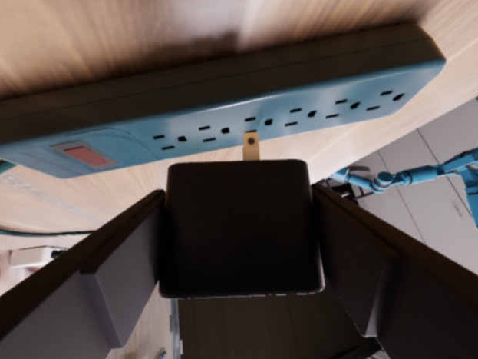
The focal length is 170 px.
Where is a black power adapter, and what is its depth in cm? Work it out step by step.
Location: (208, 213)
Edge pixels: (164, 217), (314, 211)
Span in the image = √((314 - 164)² + (217 - 211)²) = 150 px
Actual span ≈ 4.9 cm
Depth = focal length · actual span / span in the image = 170 · 4.9 / 150 = 5.6 cm
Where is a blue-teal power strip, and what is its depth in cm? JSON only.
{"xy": [142, 117], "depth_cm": 9.2}
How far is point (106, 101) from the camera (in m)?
0.10
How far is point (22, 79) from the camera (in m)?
0.10
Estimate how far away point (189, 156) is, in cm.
19.9
